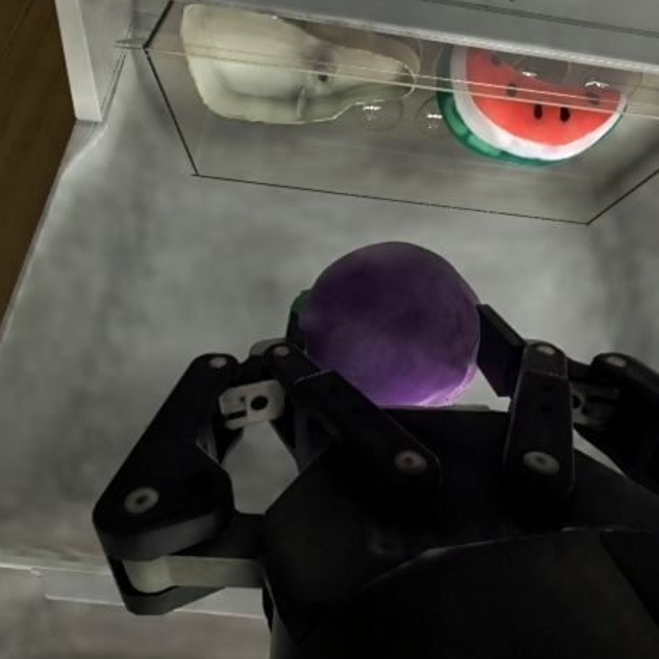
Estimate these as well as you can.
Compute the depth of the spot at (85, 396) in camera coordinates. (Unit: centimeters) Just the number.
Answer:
27.7
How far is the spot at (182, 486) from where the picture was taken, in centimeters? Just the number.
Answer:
7.4
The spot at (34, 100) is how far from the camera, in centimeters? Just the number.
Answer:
51.3
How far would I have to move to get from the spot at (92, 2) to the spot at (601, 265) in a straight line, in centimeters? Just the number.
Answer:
41.2
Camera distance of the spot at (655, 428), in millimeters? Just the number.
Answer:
102
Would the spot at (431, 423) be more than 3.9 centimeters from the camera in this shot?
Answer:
yes
